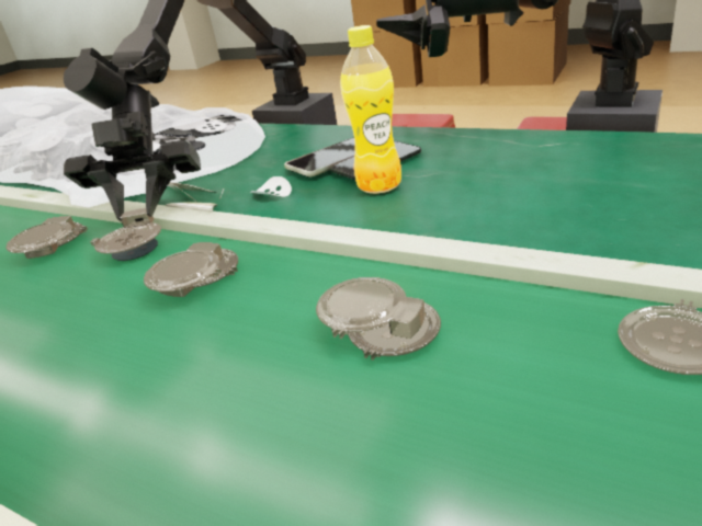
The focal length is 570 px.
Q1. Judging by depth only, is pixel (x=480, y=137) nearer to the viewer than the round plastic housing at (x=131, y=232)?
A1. no

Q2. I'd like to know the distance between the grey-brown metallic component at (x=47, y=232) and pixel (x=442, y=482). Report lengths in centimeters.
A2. 69.1 cm

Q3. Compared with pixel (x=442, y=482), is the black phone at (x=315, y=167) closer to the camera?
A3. no

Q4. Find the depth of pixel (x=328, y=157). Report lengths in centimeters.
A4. 93.6 cm

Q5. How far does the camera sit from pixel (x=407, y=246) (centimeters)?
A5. 66.5 cm

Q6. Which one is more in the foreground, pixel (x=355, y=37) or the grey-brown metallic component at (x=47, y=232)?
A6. pixel (x=355, y=37)

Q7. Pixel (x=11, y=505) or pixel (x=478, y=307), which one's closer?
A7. pixel (x=11, y=505)

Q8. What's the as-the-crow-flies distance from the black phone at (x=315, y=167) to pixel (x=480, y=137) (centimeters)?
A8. 28.4 cm

